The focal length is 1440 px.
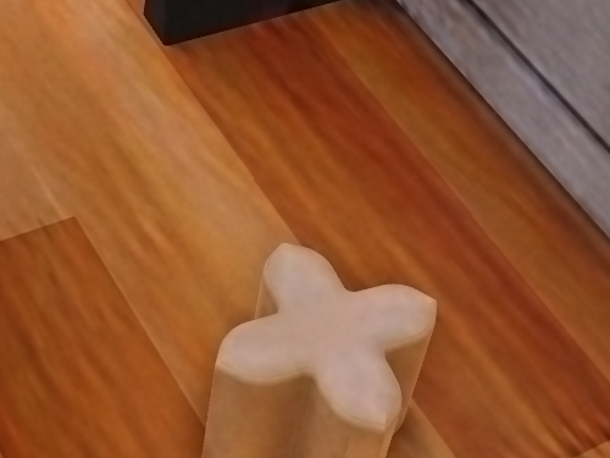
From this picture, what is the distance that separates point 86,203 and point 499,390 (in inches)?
2.87

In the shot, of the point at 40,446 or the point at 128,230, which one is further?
the point at 128,230

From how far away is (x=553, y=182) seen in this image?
0.25 metres

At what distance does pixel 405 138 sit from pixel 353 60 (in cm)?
2.1

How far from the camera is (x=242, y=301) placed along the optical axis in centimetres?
22.6

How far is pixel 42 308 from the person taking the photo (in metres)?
0.22

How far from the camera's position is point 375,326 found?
0.19 m

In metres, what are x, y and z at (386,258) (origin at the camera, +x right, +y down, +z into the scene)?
(0.013, 0.005, 0.236)

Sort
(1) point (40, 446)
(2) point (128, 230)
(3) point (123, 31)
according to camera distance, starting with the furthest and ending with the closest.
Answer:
(3) point (123, 31) → (2) point (128, 230) → (1) point (40, 446)

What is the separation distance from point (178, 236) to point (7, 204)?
0.092ft

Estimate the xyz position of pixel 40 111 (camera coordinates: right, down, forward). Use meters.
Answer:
(-0.045, -0.020, 0.247)

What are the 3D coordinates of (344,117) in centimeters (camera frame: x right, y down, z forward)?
(0.7, -2.0, 25.6)

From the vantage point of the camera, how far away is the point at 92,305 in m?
0.22

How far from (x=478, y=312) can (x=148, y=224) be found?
5.5 centimetres

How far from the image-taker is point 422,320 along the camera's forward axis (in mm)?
195

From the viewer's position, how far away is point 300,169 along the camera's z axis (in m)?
0.25

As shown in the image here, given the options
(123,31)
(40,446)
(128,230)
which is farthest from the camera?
(123,31)

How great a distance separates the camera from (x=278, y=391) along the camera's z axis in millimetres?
189

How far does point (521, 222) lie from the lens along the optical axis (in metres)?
0.24

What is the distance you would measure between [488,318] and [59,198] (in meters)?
0.07

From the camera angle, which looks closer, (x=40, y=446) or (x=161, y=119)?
(x=40, y=446)

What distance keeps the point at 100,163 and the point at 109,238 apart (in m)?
0.02
